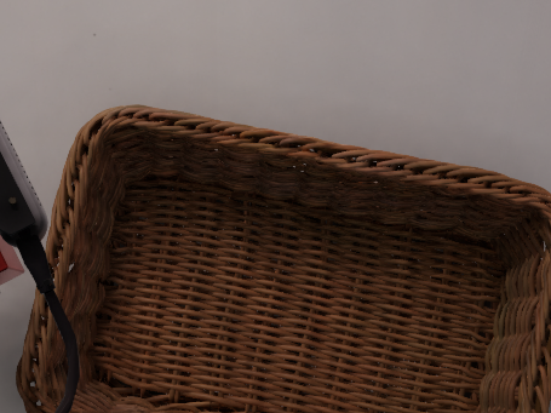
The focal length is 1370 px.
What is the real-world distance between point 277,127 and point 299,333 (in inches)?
5.11

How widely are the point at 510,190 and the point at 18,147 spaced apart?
306mm

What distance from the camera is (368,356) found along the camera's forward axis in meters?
0.831

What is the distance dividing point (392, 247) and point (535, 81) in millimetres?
139

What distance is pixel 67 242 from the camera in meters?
0.781

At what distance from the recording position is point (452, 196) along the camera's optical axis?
0.806 metres

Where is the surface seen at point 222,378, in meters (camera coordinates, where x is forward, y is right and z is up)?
(0.827, -0.032, -0.104)

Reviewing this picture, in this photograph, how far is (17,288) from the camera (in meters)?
0.847

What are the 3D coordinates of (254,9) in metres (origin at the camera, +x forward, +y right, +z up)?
(0.866, -0.013, 0.125)

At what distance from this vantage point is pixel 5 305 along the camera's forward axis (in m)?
0.846

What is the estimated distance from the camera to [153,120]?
31.32 inches

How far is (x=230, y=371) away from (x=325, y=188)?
12.5 cm

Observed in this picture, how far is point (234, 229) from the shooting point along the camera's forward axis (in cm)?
83.9

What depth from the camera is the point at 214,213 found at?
32.93 inches

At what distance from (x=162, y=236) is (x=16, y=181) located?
0.192 meters

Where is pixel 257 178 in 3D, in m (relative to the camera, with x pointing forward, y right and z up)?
(0.822, -0.011, 0.017)

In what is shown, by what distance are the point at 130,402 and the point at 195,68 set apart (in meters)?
0.213

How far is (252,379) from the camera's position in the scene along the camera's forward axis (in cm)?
82.7
